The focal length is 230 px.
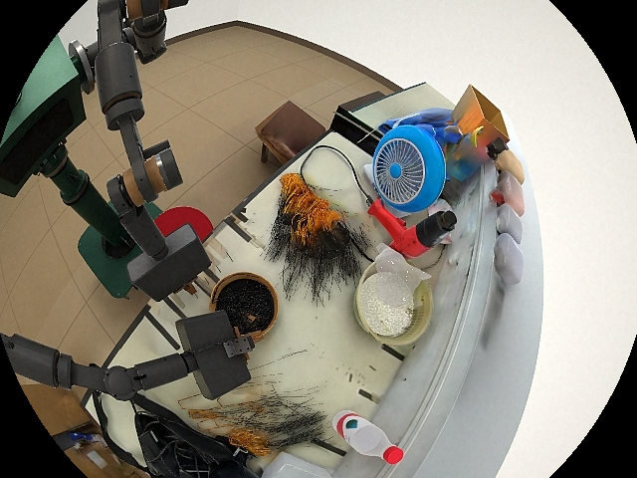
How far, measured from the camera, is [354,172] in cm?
71.9

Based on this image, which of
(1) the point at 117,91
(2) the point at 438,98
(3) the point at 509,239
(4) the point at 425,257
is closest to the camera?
(1) the point at 117,91

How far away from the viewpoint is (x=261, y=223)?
1.871 ft

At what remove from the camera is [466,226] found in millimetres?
664

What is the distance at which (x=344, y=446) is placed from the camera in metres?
0.386

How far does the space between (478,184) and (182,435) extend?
3.866 ft

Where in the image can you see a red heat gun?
(416, 247)

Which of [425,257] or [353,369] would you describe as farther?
[425,257]

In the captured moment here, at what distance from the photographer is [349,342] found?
0.504 m

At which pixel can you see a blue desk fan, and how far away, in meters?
(430, 160), 0.496 meters

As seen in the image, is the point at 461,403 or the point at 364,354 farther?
the point at 364,354

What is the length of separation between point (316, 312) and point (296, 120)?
109.3 cm

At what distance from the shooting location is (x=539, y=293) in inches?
18.13

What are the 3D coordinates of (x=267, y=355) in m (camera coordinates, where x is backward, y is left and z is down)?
(-0.447, 0.112, 0.253)

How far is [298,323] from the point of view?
0.494 meters

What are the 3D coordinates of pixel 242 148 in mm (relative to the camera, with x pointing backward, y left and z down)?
(-1580, 578, -683)

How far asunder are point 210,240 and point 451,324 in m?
0.611

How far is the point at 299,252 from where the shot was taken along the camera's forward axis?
1.820 feet

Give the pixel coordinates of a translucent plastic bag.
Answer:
(394,280)

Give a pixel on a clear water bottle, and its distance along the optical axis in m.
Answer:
(359, 429), 0.312 m

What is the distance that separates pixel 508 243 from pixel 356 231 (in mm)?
410
